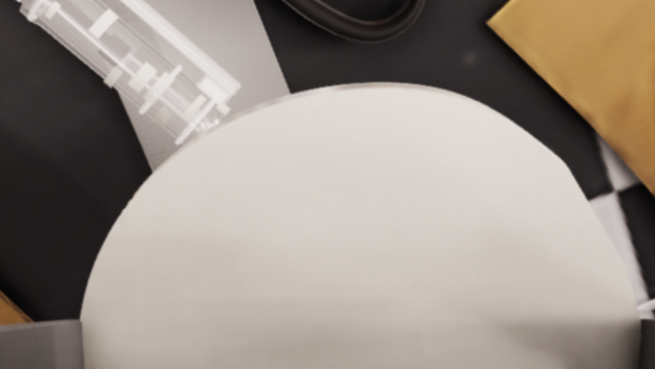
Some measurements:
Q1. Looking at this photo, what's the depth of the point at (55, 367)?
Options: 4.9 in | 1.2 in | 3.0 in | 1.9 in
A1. 4.9 in

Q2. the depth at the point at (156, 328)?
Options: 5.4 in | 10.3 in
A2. 5.4 in

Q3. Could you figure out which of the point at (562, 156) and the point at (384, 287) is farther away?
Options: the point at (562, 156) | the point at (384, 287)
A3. the point at (562, 156)

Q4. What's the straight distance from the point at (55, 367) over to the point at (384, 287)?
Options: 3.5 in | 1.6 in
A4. 1.6 in

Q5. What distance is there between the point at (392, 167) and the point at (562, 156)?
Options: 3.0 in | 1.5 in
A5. 3.0 in

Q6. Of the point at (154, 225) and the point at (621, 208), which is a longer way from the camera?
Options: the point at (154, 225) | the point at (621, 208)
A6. the point at (621, 208)

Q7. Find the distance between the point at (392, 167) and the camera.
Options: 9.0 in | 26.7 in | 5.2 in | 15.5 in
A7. 5.2 in

